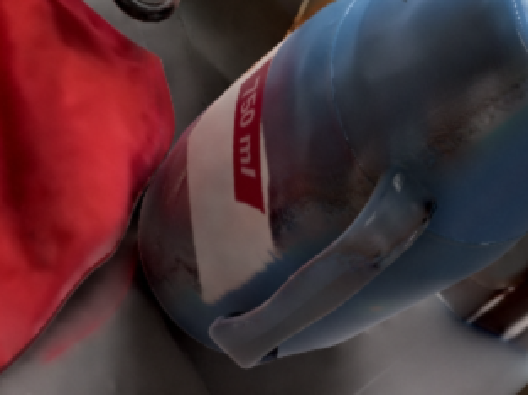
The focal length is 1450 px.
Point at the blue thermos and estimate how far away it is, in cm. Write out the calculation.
Position in the image: (265, 159)
Endpoints: (225, 91), (397, 313)
Size in the image = √((397 - 225)² + (313 - 91)²) = 281 px
True size ≈ 10.1 cm
Depth = focal length · true size / size in the image = 1450 · 10.1 / 281 = 52.1 cm
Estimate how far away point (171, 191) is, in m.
0.548
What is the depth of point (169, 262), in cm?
55.3
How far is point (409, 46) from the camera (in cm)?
44.0
